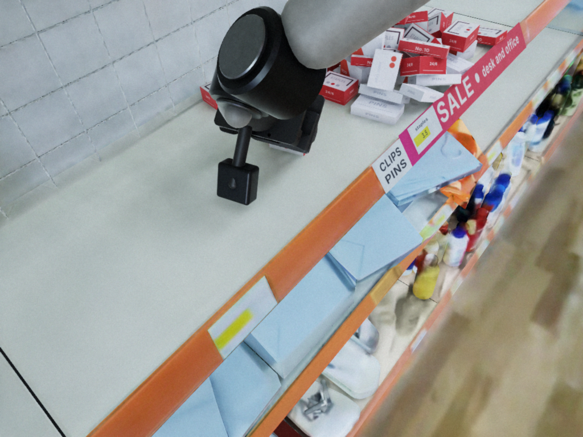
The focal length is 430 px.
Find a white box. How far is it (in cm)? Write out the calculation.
Position in the image: (384, 79)
Edge pixels: (371, 66), (397, 73)
Size in the image = √((397 − 371)² + (73 − 66)²) = 27 px
Real size ≈ 3.8 cm
Distance from the camera = focal length × real size ÷ size in the image = 430 × 3.8 ÷ 27 = 60.5 cm
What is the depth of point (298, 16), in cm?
27.2
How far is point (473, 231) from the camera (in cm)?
149.3
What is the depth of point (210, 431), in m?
0.68
